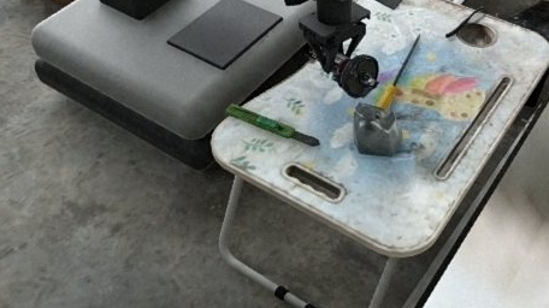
The real width of the grey faceted block at (372, 126) is roughly 8.3 centimeters.
The grey faceted block at (372, 126) has a depth from the camera of 92.4 centimeters.
The estimated distance from the grey faceted block at (372, 126) to the green utility knife at (236, 110) is 24.1 centimeters.
The green utility knife appears at a camera distance of 102.1 centimeters.
